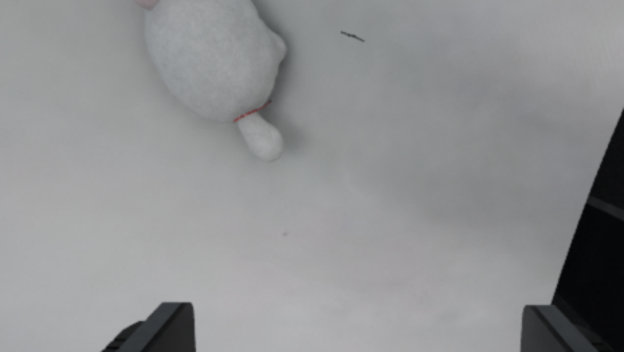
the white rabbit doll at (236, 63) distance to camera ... 13.8 inches
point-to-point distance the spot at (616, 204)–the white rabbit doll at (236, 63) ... 42.9 inches
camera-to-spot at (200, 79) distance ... 13.8 inches
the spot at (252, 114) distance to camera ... 14.8 inches
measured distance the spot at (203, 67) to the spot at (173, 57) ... 0.8 inches
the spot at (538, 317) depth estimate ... 4.9 inches
